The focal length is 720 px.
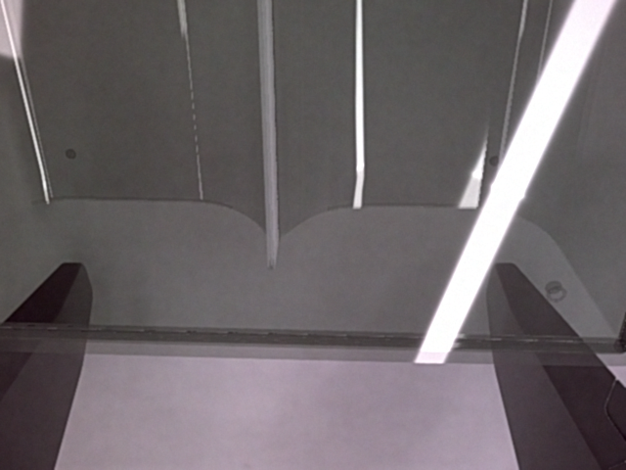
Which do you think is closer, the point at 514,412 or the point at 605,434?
the point at 605,434

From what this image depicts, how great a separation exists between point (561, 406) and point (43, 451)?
0.296 feet

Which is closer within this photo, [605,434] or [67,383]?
[605,434]

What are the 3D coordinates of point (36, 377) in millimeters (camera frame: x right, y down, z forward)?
(-48, 25, 124)

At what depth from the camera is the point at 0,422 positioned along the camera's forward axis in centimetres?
11.3

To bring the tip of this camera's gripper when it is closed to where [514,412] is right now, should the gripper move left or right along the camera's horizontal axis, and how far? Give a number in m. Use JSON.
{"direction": "right", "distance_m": 0.043}

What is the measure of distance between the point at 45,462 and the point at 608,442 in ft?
0.315

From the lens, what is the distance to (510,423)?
0.449 ft

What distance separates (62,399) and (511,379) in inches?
3.33

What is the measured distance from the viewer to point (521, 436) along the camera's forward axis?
131 mm

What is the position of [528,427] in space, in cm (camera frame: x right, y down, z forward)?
(3.8, 3.4, 12.8)

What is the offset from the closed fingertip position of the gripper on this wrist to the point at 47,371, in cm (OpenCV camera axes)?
(-4.2, 1.5, -2.0)

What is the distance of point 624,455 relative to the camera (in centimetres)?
10.3

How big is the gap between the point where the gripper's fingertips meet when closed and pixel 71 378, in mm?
47

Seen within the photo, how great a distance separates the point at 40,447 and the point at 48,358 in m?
0.016

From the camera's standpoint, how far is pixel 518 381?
5.12 inches

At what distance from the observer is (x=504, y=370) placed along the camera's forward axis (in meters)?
0.137

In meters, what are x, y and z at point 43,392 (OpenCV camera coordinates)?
(-0.048, 0.028, 0.127)

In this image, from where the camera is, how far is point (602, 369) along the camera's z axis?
0.117 m

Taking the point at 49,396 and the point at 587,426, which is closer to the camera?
the point at 587,426

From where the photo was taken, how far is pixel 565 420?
0.112 metres

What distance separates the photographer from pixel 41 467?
129 mm
